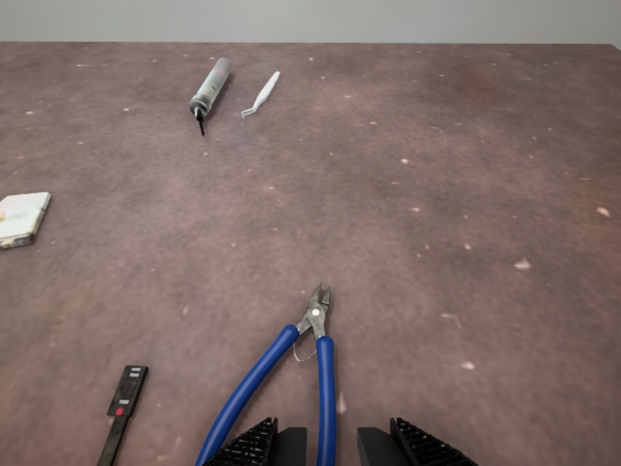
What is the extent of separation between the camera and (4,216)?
0.252 metres

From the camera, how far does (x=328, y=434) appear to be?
15.5 centimetres

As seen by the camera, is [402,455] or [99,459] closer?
[402,455]

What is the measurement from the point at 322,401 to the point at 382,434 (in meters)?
0.037

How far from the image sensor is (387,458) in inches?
4.66

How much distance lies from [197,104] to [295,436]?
0.325 metres

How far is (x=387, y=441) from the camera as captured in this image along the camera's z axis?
0.132m

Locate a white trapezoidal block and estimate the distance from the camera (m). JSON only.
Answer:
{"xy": [15, 210], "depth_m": 0.256}

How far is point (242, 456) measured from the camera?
0.114 m

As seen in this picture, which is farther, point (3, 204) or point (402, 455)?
point (3, 204)

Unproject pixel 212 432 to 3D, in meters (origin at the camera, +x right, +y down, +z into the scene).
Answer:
(-0.050, 0.102, 0.156)

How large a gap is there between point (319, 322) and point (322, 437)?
61mm

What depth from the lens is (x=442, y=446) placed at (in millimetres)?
119

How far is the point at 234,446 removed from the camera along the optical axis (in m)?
0.119

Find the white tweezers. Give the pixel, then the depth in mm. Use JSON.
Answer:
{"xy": [265, 94], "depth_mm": 370}

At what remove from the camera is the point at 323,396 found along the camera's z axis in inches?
6.52

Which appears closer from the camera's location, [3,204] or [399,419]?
[399,419]

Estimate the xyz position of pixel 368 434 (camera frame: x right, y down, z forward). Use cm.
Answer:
(2.6, 9.1, 13.8)

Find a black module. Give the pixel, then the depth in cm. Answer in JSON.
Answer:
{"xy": [129, 383], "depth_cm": 17.5}

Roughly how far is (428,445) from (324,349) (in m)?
0.073

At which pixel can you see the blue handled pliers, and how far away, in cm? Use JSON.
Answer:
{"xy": [327, 382], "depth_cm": 17.0}
